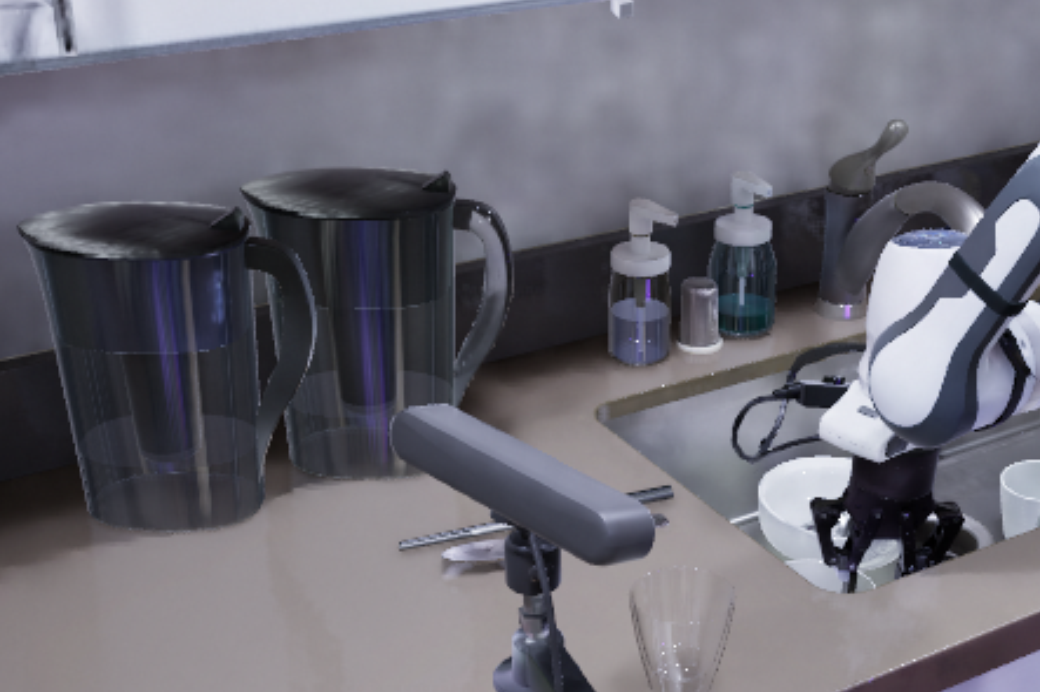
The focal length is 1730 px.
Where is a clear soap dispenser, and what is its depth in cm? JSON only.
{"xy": [630, 324], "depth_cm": 170.6}
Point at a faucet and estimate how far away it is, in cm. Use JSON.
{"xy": [848, 261], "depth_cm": 181.2}
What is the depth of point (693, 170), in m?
1.81
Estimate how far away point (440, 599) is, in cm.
134.7
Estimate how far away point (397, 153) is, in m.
1.61
